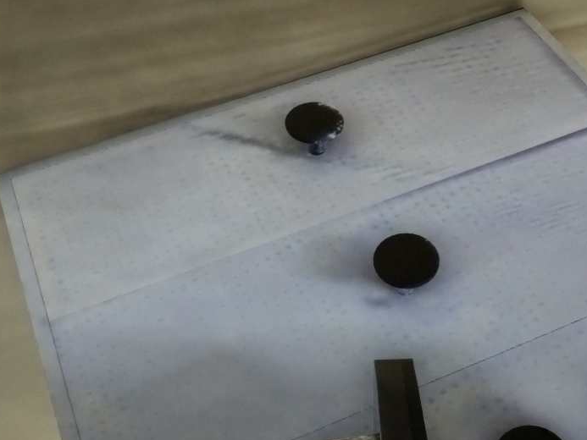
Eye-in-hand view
Input: Looking at this photo, what's the depth of the spot at (72, 363)?
(A) 9.1 cm
(B) 20.0 cm
(C) 29.6 cm
(D) 13.5 cm
Output: B
Input: What's the distance to the spot at (518, 184) from the camera position?
(A) 14.4 cm
(B) 34.6 cm
(C) 53.5 cm
(D) 22.3 cm
Output: D
Input: Give the depth of the spot at (554, 289) relative to the camera.
(A) 20.1 cm
(B) 11.3 cm
Output: A
Input: If I drew a straight line from the spot at (494, 252) to the spot at (72, 363), how long would it be?
(A) 10.2 cm
(B) 21.5 cm
Output: A
Input: The spot at (419, 78) from the spot at (554, 289), distance?
(A) 11.6 cm
(B) 8.2 cm
(C) 16.6 cm
Output: B
Input: From the camera's point of view, is the spot at (205, 99) or the spot at (367, 278) farther away?
(A) the spot at (367, 278)
(B) the spot at (205, 99)
Output: B
Input: Find the depth of the spot at (419, 78).
(A) 25.4 cm
(B) 14.9 cm
Output: A
Input: Depth of the spot at (494, 252) from the viewer?
(A) 35.5 cm
(B) 60.0 cm
(C) 21.0 cm
Output: C
